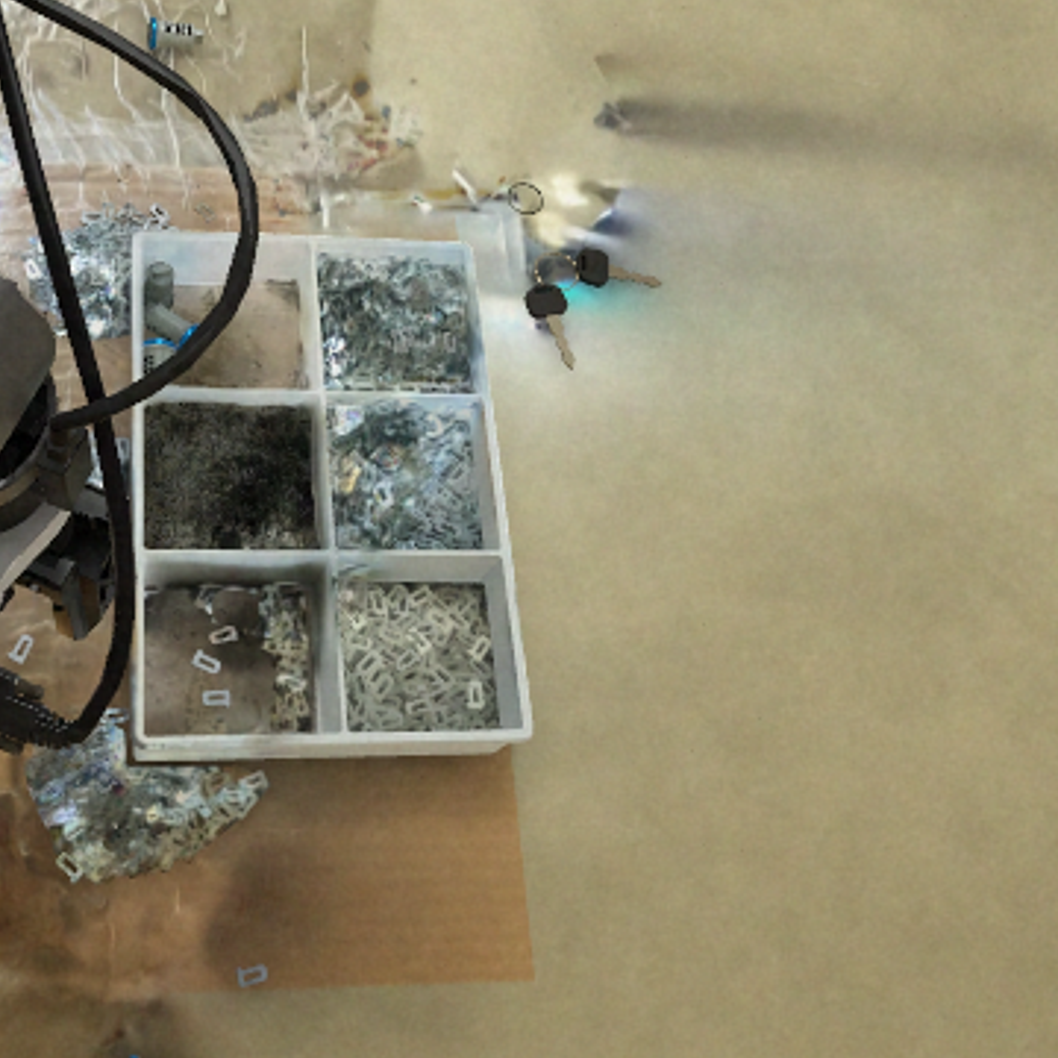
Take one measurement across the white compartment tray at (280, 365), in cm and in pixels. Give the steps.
True span ≈ 16.2 cm
Edges: (132, 499), (502, 490)
Span in pixels = √((502 - 132)² + (499 - 490)²) = 370 px
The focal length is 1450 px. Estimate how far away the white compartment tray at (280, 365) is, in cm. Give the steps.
Distance = focal length × true span / span in pixels = 1450 × 16.2 / 370 = 63.5 cm
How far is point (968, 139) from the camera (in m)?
0.850
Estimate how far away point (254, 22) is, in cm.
79.7
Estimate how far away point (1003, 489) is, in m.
0.739
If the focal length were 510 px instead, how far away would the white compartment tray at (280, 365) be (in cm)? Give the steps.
Distance = focal length × true span / span in pixels = 510 × 16.2 / 370 = 22.3 cm
